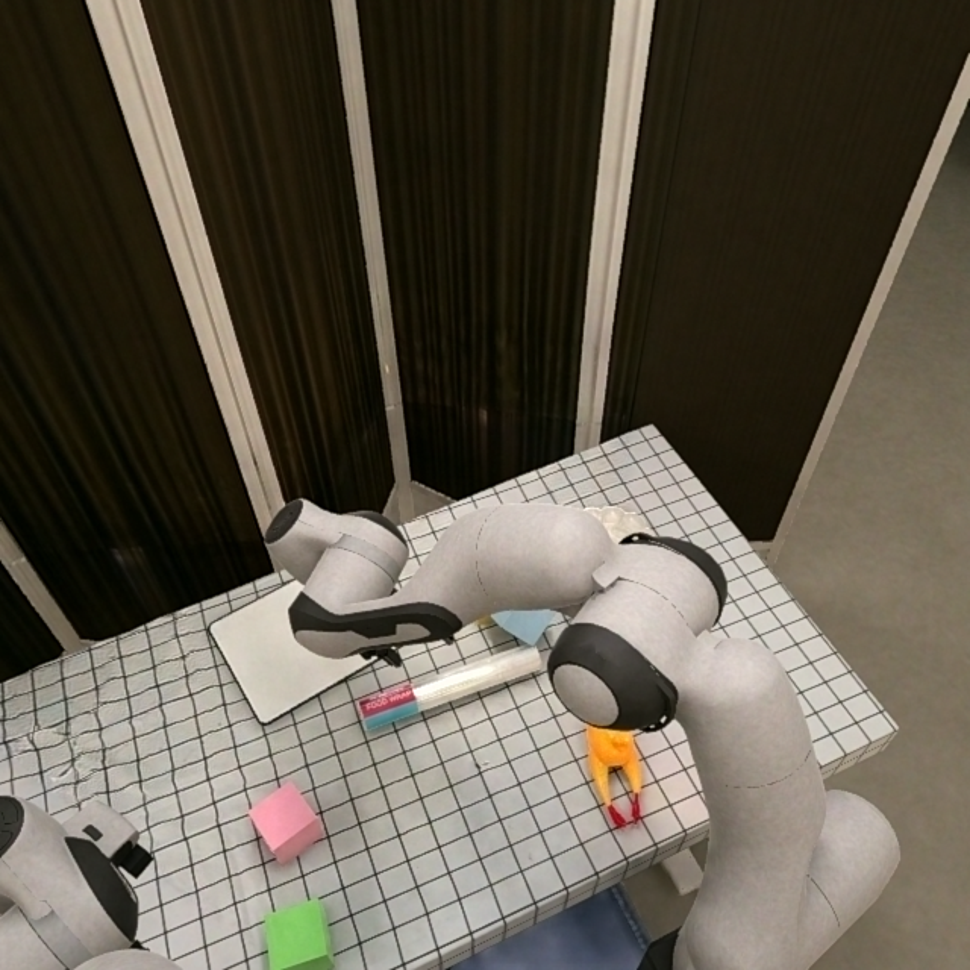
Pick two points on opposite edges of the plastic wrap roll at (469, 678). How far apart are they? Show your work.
Physical size ≈ 29.8 cm
Opposite edges: (360, 716), (539, 655)
Apparent size = √((539 − 360)² + (716 − 655)²) = 189 px
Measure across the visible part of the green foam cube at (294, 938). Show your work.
Physical size ≈ 7.8 cm
Opposite edges: (266, 943), (328, 933)
Apparent size = √((328 − 266)² + (943 − 933)²) = 63 px
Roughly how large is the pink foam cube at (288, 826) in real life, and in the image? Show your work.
Physical size ≈ 9.2 cm
Opposite edges: (267, 797), (304, 848)
Apparent size = √((304 − 267)² + (848 − 797)²) = 63 px
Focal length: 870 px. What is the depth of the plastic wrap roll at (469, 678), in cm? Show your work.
Distance from the camera = focal length × physical size ÷ apparent size = 870 × 29.8 ÷ 189 = 137.2 cm
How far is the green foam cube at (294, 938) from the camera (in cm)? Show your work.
Distance from the camera = focal length × physical size ÷ apparent size = 870 × 7.8 ÷ 63 = 107.7 cm
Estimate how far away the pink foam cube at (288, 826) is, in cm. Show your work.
Distance from the camera = focal length × physical size ÷ apparent size = 870 × 9.2 ÷ 63 = 127.0 cm
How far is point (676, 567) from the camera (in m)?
0.828
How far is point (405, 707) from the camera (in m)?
1.363
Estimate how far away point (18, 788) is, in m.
1.321
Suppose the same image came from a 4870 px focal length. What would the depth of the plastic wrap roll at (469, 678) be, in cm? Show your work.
Distance from the camera = focal length × physical size ÷ apparent size = 4870 × 29.8 ÷ 189 = 767.9 cm
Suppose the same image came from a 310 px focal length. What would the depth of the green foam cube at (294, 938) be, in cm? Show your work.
Distance from the camera = focal length × physical size ÷ apparent size = 310 × 7.8 ÷ 63 = 38.4 cm
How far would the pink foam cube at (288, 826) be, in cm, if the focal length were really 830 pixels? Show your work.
Distance from the camera = focal length × physical size ÷ apparent size = 830 × 9.2 ÷ 63 = 121.2 cm
